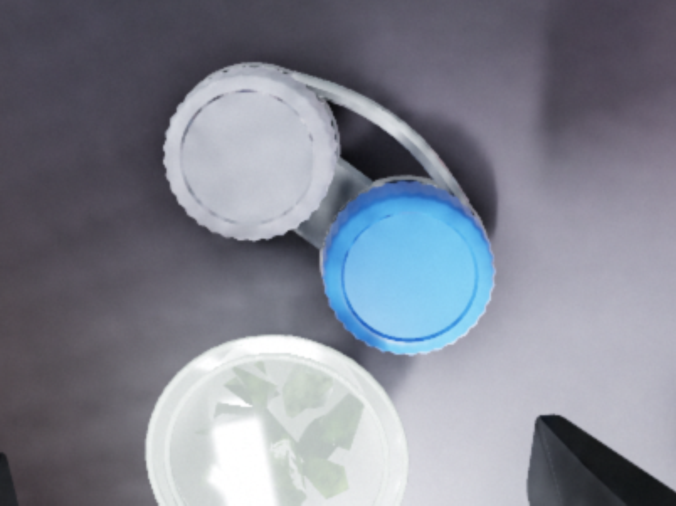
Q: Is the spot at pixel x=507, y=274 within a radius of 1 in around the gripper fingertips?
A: no
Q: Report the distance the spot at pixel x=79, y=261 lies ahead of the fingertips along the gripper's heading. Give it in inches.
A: 2.2
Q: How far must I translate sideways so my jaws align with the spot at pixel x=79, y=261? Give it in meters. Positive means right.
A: -0.035
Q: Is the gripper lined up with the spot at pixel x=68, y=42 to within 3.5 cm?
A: no
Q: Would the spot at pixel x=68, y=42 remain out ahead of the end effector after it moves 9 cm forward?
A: no
